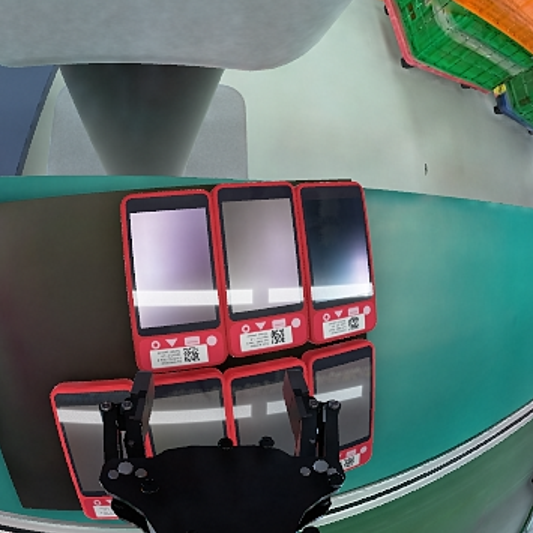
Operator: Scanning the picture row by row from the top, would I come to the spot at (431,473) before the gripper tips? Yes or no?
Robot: No.
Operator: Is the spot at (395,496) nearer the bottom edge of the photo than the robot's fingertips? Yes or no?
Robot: Yes.
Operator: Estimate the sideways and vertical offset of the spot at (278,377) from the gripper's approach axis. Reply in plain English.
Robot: The sideways and vertical offset from the gripper's axis to the spot at (278,377) is 1.7 inches to the right and 1.6 inches down.
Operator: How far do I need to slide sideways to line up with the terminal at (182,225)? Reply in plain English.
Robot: The lateral shift required before the jaws line up with the terminal at (182,225) is 0.9 inches to the left.
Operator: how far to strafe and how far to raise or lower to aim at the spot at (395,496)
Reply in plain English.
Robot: Depth aside, aligning with the spot at (395,496) needs a move of 7.7 inches to the right and 9.0 inches down.
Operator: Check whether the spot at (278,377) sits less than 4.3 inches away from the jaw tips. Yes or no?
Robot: yes
